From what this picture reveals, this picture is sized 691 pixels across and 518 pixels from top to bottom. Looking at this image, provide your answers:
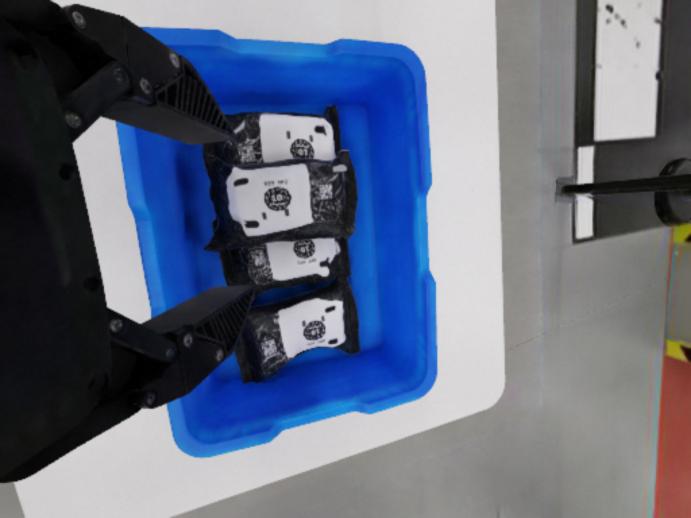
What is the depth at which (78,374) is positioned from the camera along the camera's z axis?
69mm

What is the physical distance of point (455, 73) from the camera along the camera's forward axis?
1.358 ft

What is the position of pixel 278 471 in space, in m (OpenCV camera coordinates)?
(-0.083, 0.264, 0.412)

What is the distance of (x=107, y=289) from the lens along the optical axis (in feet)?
1.077

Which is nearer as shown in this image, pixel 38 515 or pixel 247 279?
pixel 247 279

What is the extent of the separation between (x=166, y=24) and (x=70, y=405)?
37.1cm

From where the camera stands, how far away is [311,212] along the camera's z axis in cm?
28.5

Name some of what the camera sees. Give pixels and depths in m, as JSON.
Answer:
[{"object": "black packet", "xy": [242, 189], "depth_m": 0.263}]

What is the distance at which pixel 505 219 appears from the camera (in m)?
1.400

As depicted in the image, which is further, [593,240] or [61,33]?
[593,240]

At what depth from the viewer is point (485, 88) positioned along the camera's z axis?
1.410ft

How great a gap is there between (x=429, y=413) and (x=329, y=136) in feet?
1.300

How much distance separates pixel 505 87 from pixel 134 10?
4.526 ft

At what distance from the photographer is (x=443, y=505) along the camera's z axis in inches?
59.56

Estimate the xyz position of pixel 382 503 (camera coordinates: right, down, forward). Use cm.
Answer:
(15.8, 104.0, 140.6)

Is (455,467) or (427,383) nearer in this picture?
(427,383)

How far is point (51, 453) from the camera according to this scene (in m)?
0.080

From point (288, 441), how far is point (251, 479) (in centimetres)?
6.0
